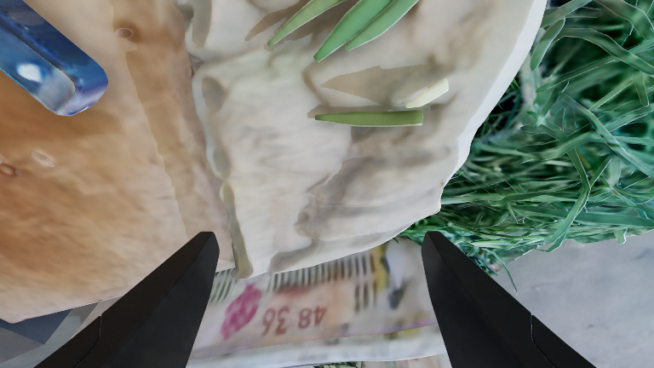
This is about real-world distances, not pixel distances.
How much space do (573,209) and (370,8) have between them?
0.272 meters

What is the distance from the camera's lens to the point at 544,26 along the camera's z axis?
21.8cm

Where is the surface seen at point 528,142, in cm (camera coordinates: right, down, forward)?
(19.5, -4.0, 27.3)

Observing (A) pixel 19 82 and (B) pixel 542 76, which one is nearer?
(A) pixel 19 82

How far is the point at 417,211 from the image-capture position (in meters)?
0.163

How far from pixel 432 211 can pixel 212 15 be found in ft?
0.487

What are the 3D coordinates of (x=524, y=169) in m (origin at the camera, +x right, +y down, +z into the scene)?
(0.202, -0.015, 0.288)

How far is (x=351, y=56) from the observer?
0.107 m

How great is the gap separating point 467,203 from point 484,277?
299mm

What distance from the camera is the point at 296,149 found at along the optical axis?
0.131 meters

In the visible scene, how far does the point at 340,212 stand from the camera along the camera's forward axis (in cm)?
15.4

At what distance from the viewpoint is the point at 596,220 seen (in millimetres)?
286

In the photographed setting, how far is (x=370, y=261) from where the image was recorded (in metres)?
0.419

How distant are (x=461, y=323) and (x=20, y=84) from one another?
0.182 meters

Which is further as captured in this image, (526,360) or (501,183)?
(501,183)

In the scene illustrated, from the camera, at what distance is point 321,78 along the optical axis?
0.112 meters

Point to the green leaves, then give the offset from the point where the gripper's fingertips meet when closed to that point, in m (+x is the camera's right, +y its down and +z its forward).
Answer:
(565, 98), offset (0.205, -0.092, 0.144)

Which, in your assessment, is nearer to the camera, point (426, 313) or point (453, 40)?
point (453, 40)
